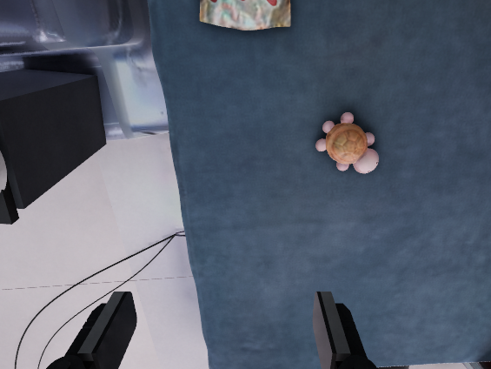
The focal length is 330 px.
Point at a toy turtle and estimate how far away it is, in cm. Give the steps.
Position in the image: (342, 145)
Edges: (325, 121), (372, 169)
Apparent span = √((372 − 325)² + (169 − 121)²) = 67 px
Actual span ≈ 8.5 cm
Distance from the camera = focal length × actual span / apparent span = 330 × 8.5 / 67 = 41.9 cm
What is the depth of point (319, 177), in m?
0.444
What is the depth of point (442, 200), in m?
0.469
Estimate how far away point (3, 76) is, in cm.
55.0
